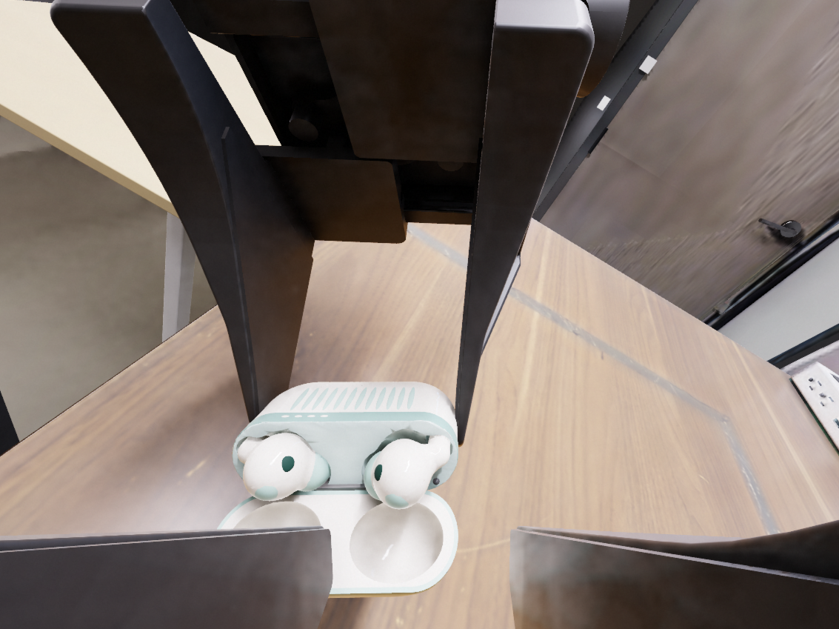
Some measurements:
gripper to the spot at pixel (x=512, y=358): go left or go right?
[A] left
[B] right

[B]

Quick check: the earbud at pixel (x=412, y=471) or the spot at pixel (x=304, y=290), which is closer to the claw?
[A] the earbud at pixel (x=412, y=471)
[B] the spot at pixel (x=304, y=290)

[A]

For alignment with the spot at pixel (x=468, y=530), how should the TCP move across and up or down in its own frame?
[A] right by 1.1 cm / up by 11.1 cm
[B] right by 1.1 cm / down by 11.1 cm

[B]

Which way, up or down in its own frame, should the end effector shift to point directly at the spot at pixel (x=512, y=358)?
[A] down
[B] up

[A]

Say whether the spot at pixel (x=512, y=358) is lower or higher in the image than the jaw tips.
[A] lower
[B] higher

[B]

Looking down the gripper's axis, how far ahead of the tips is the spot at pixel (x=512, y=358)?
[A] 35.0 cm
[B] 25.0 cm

[B]

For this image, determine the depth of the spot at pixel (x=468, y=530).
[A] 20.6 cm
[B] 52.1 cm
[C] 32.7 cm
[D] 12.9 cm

[A]

